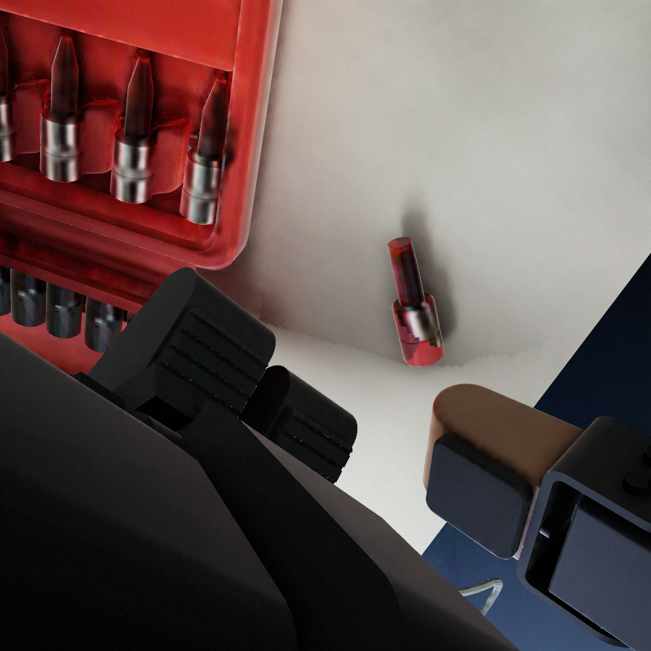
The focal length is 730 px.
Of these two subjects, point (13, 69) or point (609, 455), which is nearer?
point (609, 455)

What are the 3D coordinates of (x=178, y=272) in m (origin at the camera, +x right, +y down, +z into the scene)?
(-0.028, -0.010, 0.140)

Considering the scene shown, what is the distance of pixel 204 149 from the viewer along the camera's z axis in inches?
7.35

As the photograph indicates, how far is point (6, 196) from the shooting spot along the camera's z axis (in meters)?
0.214

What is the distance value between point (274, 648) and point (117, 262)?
18.8 cm

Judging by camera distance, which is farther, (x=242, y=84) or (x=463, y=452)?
(x=242, y=84)

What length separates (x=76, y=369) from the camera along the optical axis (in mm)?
251

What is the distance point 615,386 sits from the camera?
3.453ft

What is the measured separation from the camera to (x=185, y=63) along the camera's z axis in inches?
7.37

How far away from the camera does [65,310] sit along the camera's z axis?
0.230m

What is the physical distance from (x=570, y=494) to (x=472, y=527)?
0.021 metres

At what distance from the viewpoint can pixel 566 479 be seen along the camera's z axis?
0.129 metres

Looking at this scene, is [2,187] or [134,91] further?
[2,187]

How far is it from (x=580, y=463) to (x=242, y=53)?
0.376 feet

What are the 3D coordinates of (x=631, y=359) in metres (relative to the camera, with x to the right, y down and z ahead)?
(0.426, 0.047, 1.022)

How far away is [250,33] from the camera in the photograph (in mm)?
165

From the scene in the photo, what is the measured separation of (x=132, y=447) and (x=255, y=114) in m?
0.145
